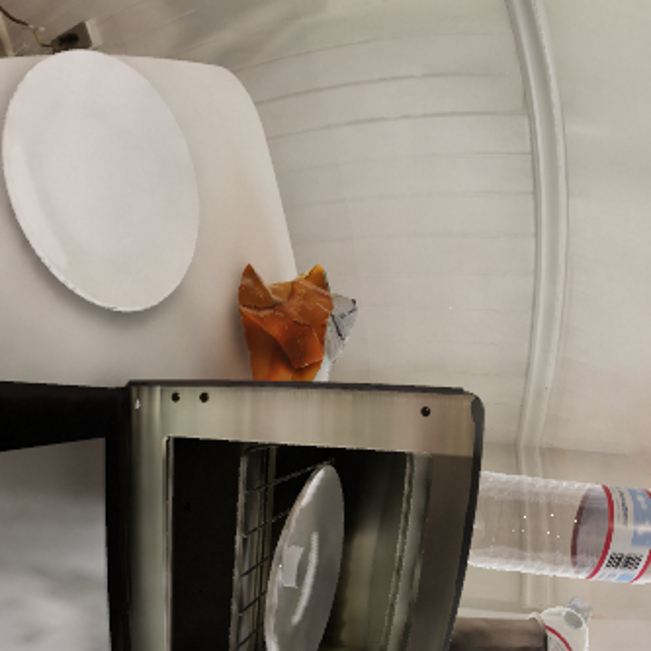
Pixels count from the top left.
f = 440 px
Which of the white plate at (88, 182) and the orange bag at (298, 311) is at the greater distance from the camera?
the orange bag
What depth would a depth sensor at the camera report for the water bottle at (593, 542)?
218 millimeters
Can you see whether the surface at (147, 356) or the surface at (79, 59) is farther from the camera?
the surface at (147, 356)
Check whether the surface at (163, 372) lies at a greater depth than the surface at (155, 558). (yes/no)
yes
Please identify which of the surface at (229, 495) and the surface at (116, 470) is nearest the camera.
the surface at (116, 470)
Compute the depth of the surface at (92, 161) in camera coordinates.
226 millimeters
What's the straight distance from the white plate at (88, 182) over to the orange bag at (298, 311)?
246 millimeters
